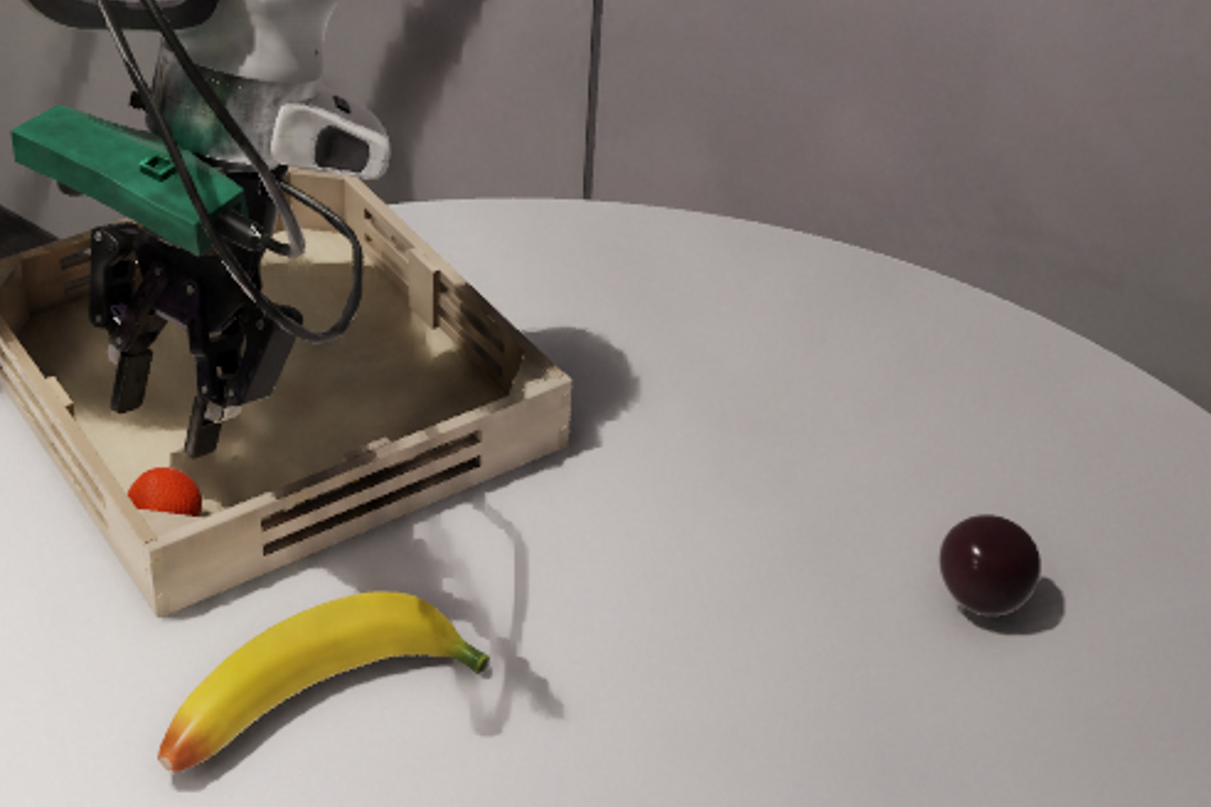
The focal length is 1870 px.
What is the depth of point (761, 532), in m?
1.10
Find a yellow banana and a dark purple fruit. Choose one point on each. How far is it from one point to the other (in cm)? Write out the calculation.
Yellow banana: pixel (348, 631), depth ≈ 99.5 cm
Dark purple fruit: pixel (993, 581), depth ≈ 101.3 cm
Difference across the image ≈ 34.9 cm
Depth difference = 101.3 - 99.5 = 1.8 cm
Straight-line distance = √(difference across the image² + depth difference²) = √(34.9² + 1.8²) = 34.9 cm
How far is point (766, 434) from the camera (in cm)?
116.9
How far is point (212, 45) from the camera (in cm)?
95.5
